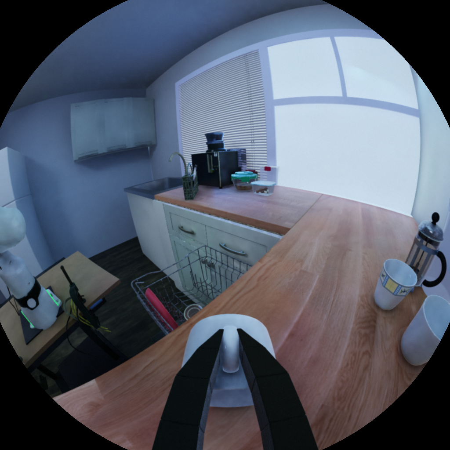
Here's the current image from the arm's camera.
Camera view: the small white cup at (397, 276) left or right of the gripper? Tell me briefly.
=> I'm going with right.
How far does the camera sit from the small white cup at (397, 276)? (Unit: cm) Tell me briefly.
=> Its depth is about 20.4 cm.
Along the approach vector, what's the offset from the TCP to the french press at (413, 255)? (Unit: cm) Tell me briefly.
=> 9.9 cm more.
how far left or right do the fingers have to go to be in line with the french press at (413, 255)
(Unit: cm) Tell me briefly.
=> I'd say 41.7 cm to the right.
